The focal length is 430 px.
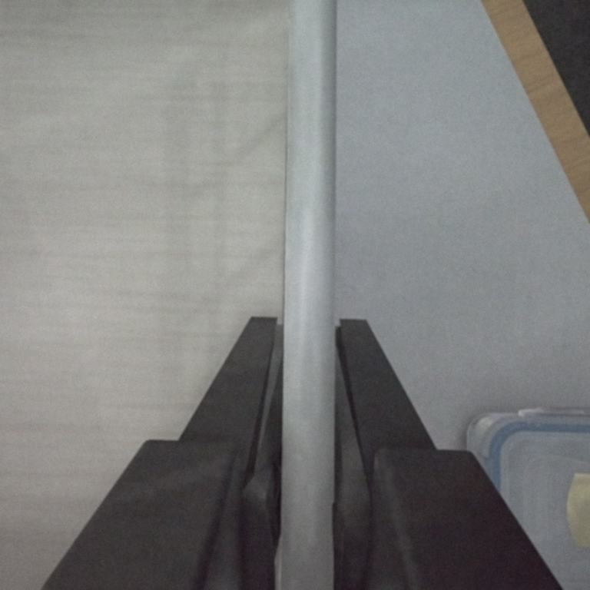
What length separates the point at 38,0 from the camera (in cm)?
9.5

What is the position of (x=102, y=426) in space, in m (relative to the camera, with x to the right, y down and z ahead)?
(-0.039, 0.026, 0.087)

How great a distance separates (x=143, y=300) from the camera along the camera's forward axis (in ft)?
0.291

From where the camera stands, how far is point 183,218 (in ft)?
0.294

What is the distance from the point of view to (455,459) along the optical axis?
31mm

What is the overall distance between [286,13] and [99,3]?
0.041 m

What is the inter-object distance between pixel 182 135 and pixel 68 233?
3.1 centimetres

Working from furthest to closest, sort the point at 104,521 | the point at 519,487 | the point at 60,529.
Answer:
the point at 519,487
the point at 60,529
the point at 104,521

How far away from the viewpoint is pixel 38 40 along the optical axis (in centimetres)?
9.4

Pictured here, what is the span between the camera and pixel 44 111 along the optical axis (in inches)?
3.64

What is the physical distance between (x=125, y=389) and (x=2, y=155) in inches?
2.21

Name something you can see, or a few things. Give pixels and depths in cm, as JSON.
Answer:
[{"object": "small clear food container", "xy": [476, 442], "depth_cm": 25.9}]

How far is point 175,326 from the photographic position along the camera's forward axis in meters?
0.088

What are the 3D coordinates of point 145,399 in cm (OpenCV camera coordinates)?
(-3.0, 2.1, 8.7)

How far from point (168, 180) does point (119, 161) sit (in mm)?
11

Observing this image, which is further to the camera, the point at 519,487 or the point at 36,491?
the point at 519,487

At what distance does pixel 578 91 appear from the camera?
2.951 feet

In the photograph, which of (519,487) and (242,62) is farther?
(519,487)
